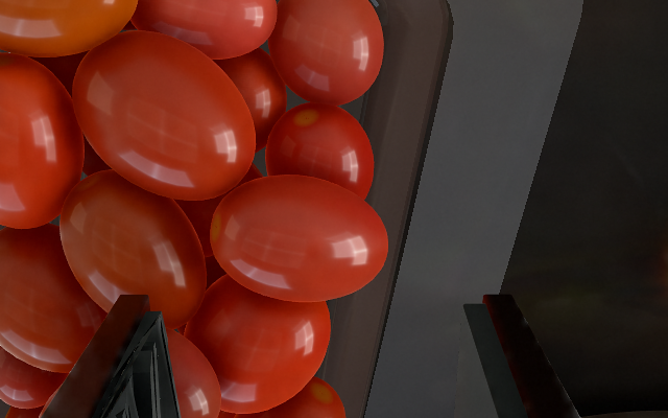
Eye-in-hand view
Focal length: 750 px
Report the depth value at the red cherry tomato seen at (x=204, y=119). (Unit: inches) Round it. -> 5 in.
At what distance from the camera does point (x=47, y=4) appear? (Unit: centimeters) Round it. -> 11 cm.
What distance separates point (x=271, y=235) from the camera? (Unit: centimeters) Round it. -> 12 cm.
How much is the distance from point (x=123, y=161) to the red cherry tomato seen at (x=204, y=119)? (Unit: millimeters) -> 15 mm.
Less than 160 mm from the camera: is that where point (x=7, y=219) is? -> Yes.
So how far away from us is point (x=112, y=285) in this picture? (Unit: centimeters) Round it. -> 13 cm.
